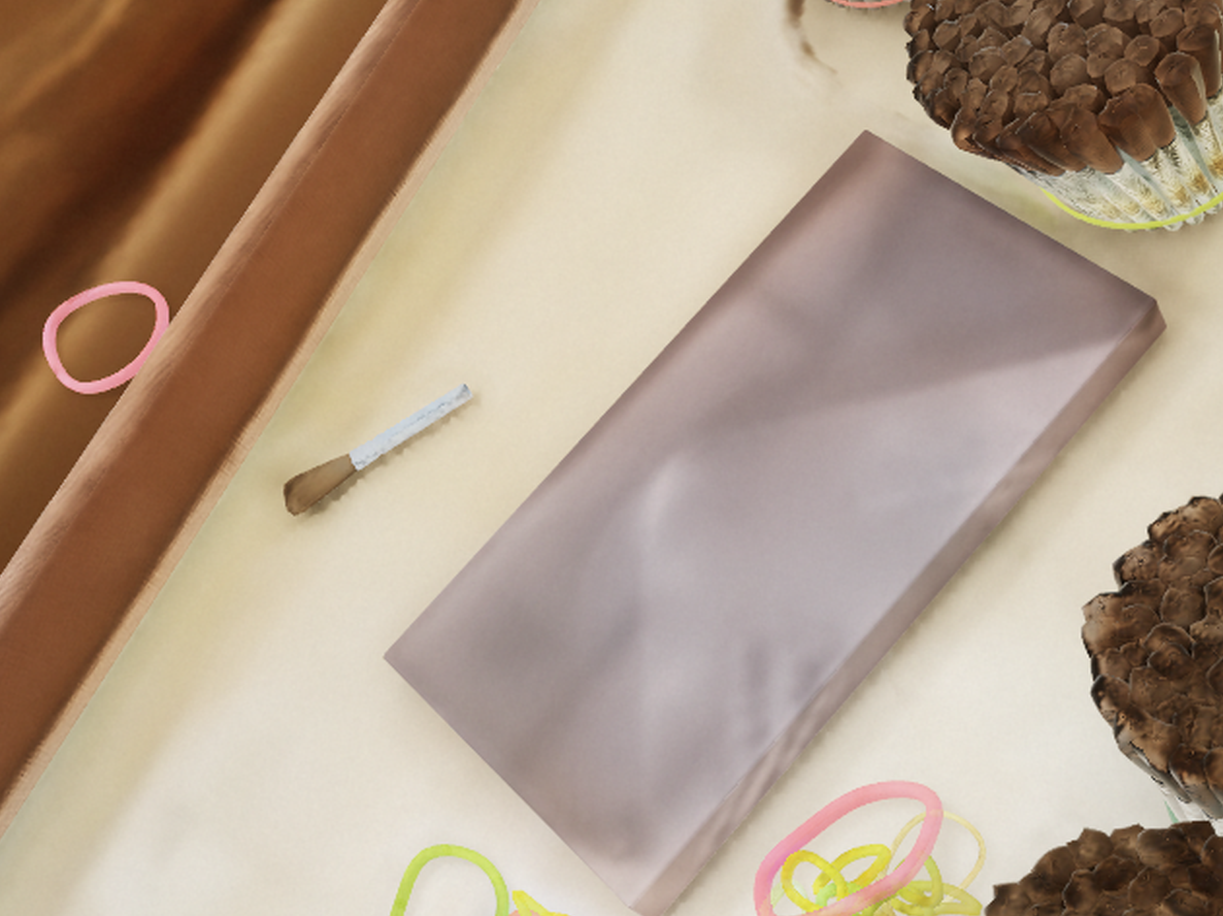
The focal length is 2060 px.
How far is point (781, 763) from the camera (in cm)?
45.9
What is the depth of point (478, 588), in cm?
50.4
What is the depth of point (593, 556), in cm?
49.6
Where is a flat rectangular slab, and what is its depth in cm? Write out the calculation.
Location: (928, 348)
Edges: (515, 793), (1015, 216)
Span in the image = √((1015 − 515)² + (793 − 216)²) = 763 px
Physical span ≈ 18.0 cm
Depth = focal length × physical span / span in the image = 2060 × 18.0 / 763 = 48.6 cm
